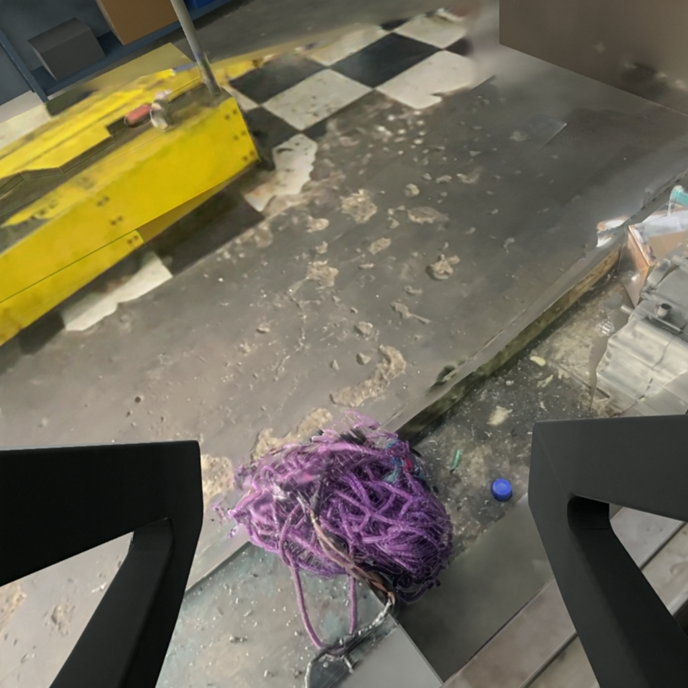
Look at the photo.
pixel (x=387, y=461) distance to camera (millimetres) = 730
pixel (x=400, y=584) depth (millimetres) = 686
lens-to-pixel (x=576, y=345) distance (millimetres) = 976
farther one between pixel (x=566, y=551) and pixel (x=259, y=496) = pixel (x=259, y=496)
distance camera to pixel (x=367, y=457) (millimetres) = 725
